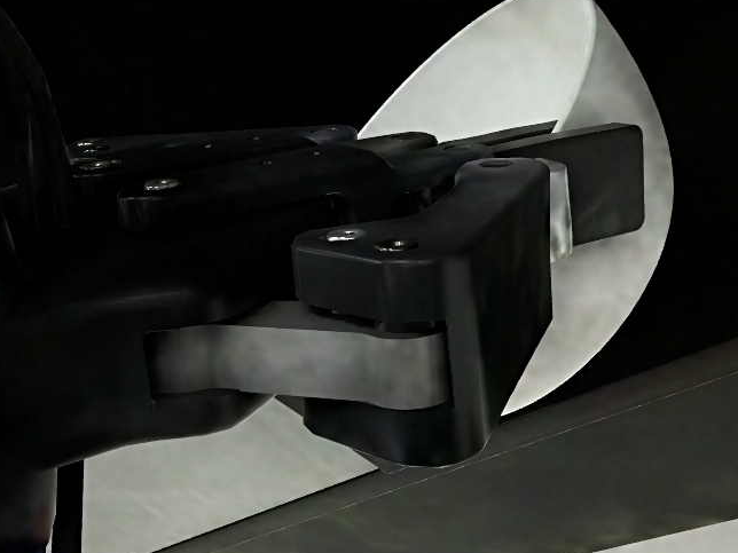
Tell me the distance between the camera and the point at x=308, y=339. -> 138 mm.
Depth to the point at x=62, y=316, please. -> 135 mm.
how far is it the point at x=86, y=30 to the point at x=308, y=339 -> 238 mm.
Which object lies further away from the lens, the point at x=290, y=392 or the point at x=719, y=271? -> The point at x=719, y=271.
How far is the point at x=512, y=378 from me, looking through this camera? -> 155 mm.
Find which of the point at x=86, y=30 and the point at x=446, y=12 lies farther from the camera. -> The point at x=446, y=12.
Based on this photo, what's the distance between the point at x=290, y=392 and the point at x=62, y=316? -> 29 mm.
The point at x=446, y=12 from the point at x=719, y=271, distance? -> 206 mm.
